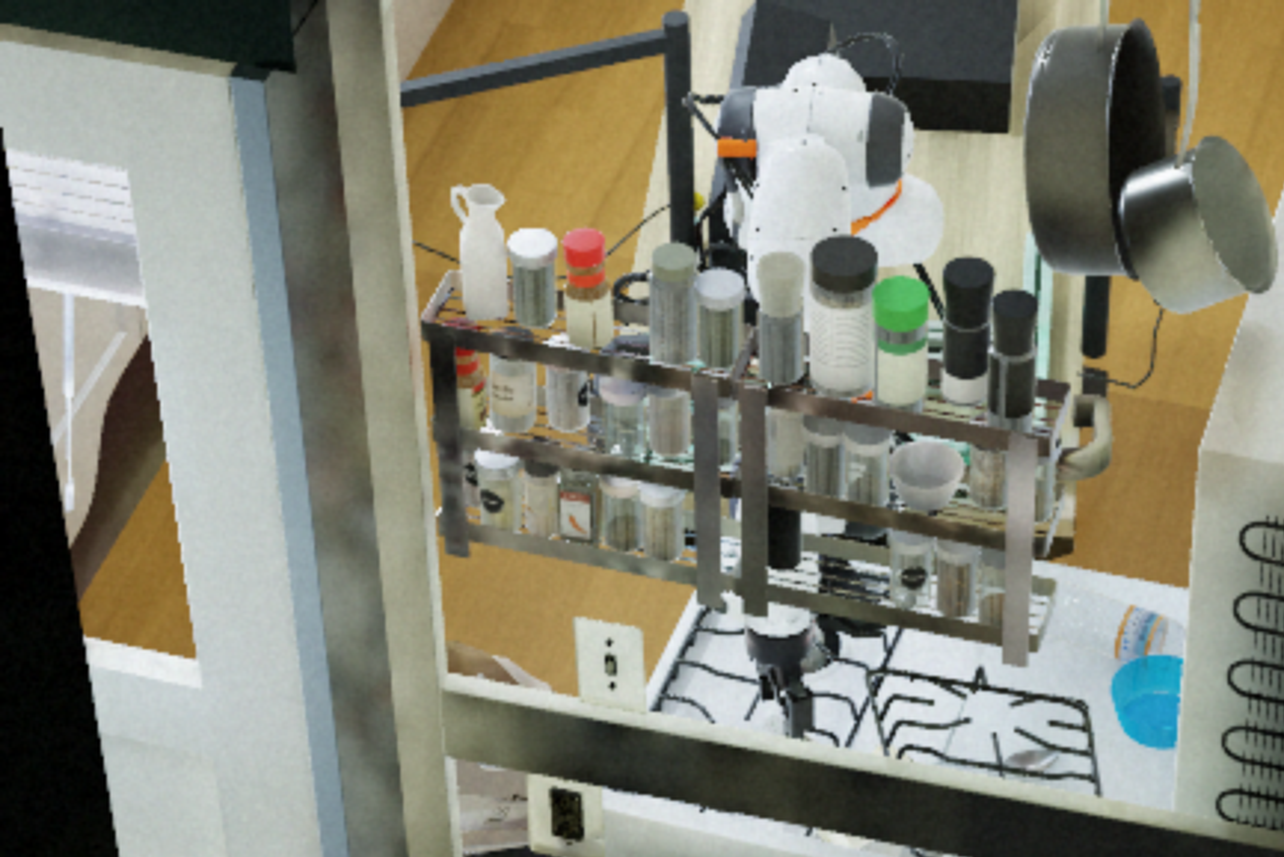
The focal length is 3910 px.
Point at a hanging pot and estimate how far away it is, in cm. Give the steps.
Position in the image: (1077, 170)
Edge pixels: (1094, 27), (1094, 275)
Apparent span = 275 - 27 = 248 px
True span ~ 23.1 cm
Distance from the camera = focal length * true span / apparent span = 3910 * 23.1 / 248 = 364.2 cm
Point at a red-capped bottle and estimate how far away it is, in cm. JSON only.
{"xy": [579, 256], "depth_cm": 366.9}
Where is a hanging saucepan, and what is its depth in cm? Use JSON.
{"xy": [1181, 217], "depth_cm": 364.6}
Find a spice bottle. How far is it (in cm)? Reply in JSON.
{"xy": [668, 333], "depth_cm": 369.1}
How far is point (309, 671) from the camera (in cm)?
387.4
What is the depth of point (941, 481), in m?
3.778
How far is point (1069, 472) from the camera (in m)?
4.795
